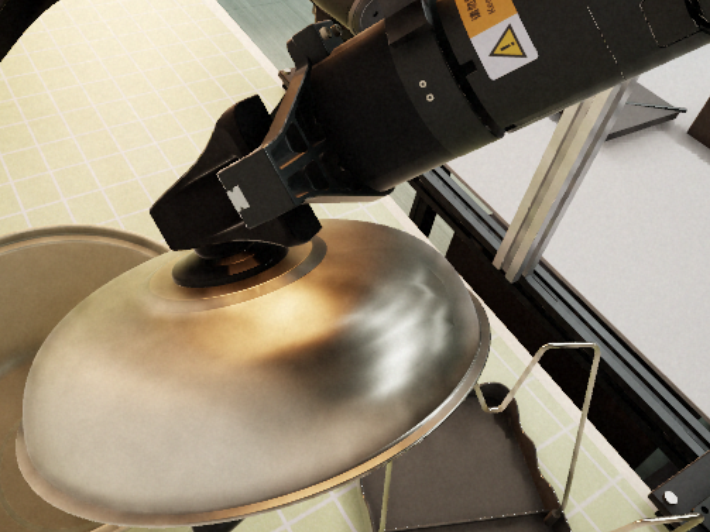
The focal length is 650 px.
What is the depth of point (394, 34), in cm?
20.8
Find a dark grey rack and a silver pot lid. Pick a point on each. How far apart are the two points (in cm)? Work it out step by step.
Dark grey rack: pixel (473, 525), depth ≈ 46.0 cm
Silver pot lid: pixel (182, 335), depth ≈ 24.0 cm
Difference across the image ≈ 25.1 cm
Depth difference = 46.0 - 24.0 = 22.0 cm
Straight-line distance = √(difference across the image² + depth difference²) = √(25.1² + 22.0²) = 33.4 cm
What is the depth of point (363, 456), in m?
0.21
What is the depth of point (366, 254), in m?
0.28
